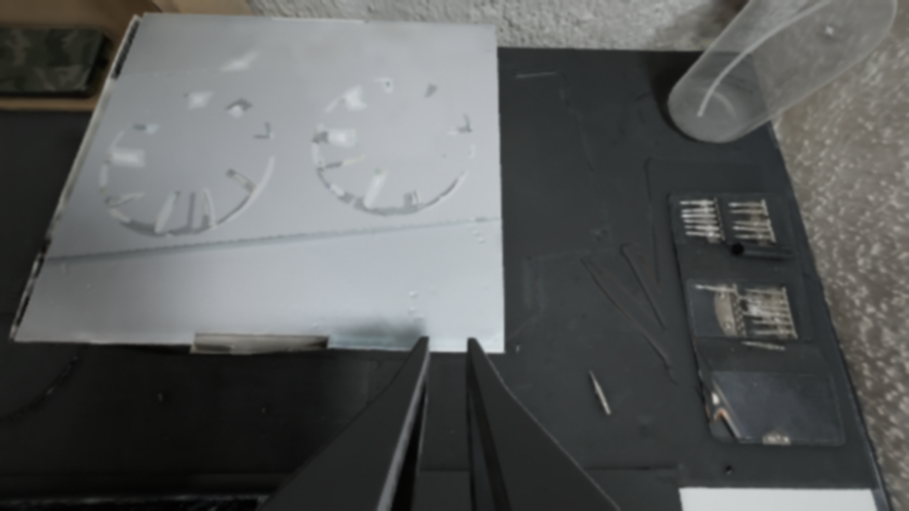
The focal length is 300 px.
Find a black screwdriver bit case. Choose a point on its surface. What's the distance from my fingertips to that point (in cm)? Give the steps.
Where the fingertips would meet: at (448, 350), depth ≈ 10.9 cm
Black screwdriver bit case: at (790, 402), depth ≈ 22.3 cm
Ahead = object depth - fingertip depth = 22.3 - 10.9 = 11.4 cm
Right of the fingertips ≈ 25.6 cm
Down from the fingertips ≈ 7.6 cm
Total distance = √(ahead² + right² + down²) = √(11.4² + 25.6² + 7.6²) = 29.0 cm
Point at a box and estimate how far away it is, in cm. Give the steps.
Pixel: (367, 136)
Edges: (66, 179), (501, 193)
Size in pixels = √((501 - 66)² + (193 - 179)²) = 435 px
Real size ≈ 23.2 cm
Distance from the camera = focal length · real size / size in pixels = 300 · 23.2 / 435 = 16.0 cm
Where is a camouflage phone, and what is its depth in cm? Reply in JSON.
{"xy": [51, 50], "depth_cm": 28.5}
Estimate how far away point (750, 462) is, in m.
0.215
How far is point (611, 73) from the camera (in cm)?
30.9
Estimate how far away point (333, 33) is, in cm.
18.8
